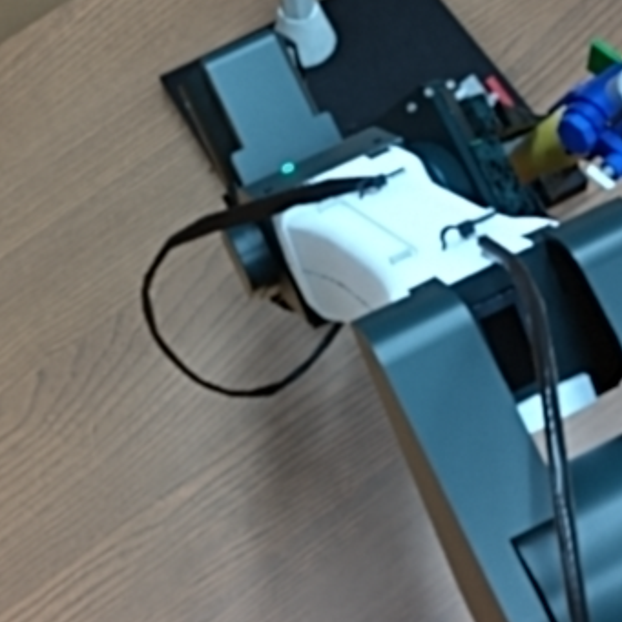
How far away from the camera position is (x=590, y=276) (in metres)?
0.436

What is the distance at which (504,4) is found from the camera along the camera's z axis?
1065mm

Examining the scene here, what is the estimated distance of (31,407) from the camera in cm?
94.1

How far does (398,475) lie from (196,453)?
12.2cm

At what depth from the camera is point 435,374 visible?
42.8 centimetres

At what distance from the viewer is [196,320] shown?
37.82 inches

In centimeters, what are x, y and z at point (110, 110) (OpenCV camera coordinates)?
(-14.1, -14.1, 105.4)

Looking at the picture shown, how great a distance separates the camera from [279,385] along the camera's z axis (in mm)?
824

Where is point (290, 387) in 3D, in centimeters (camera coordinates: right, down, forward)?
(-1.2, 4.7, 93.0)

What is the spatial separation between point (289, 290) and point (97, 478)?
0.308 metres

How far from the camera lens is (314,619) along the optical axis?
856 mm

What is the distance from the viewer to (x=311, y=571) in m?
0.870
